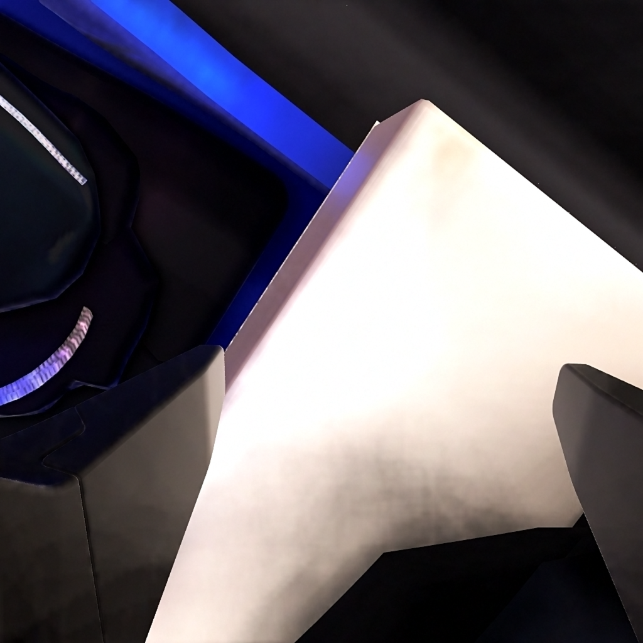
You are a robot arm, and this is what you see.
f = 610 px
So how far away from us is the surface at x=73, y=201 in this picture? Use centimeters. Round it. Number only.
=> 46
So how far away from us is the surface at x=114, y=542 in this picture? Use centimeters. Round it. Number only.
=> 7
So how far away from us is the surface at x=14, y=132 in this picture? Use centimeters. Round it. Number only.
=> 44
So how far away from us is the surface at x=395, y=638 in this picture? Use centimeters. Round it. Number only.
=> 16
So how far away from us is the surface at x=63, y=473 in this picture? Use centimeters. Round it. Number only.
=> 6
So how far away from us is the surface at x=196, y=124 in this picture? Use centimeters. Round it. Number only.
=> 51
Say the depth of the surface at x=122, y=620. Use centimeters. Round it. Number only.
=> 7
